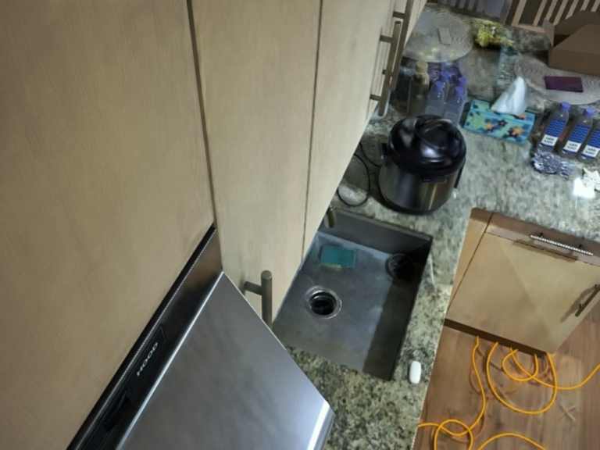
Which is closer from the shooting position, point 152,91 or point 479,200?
point 152,91

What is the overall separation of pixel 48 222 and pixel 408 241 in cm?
158.6

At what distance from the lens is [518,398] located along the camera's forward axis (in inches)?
90.24

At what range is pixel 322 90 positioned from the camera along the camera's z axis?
694 millimetres

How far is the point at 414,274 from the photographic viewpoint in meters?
1.807

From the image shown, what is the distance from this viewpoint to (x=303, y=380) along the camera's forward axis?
503 millimetres

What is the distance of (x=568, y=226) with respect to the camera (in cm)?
178.5

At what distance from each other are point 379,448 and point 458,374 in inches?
45.33

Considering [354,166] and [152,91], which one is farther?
[354,166]

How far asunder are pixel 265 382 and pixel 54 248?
0.864 ft

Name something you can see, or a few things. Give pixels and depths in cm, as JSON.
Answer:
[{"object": "sponge", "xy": [346, 255], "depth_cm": 182.0}, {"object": "water bottle", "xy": [458, 98], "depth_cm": 190.6}, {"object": "cabinet door", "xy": [543, 283], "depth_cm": 202.7}, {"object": "pressure cooker", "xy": [417, 153], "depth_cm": 162.6}, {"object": "tissue box", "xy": [503, 120], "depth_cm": 198.9}]

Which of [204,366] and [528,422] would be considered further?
[528,422]

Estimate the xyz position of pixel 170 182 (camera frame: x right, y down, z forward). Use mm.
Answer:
(-88, -29, 377)

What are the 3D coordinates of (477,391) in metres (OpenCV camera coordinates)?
(0.739, 0.694, 2.303)

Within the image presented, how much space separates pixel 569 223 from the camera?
1794mm

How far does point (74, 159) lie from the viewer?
0.271 metres

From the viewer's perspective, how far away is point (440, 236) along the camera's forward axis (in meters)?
1.737

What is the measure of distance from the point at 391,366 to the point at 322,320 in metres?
0.242
